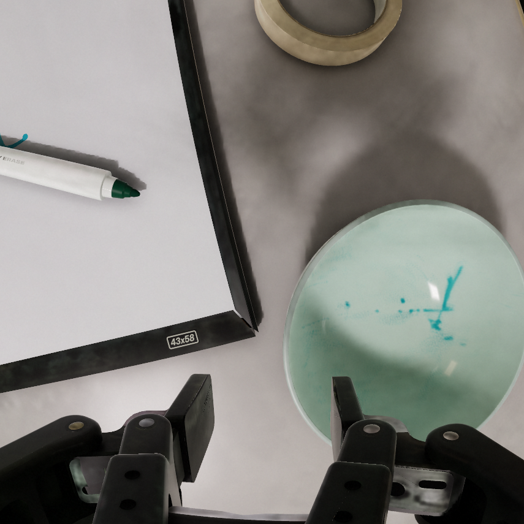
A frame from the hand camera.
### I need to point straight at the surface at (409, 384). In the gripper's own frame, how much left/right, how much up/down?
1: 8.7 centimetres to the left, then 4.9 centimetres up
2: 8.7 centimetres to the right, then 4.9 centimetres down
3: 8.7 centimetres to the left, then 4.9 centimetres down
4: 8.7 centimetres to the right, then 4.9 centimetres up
2

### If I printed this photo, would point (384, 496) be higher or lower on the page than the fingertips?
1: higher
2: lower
2

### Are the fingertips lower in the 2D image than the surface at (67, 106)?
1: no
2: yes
2

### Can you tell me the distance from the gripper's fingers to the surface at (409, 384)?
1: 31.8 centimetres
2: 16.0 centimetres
2

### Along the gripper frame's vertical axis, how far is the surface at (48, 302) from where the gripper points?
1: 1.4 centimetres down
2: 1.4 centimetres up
2

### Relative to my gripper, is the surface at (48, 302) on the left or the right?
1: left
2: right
1

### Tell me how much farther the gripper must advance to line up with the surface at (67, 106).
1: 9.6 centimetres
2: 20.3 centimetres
1

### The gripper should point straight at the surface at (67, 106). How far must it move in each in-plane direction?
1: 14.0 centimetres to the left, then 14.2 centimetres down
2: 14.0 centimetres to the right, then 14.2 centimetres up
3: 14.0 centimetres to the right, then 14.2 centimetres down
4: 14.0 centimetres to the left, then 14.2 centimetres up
4

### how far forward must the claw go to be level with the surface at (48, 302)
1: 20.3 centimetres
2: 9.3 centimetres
2

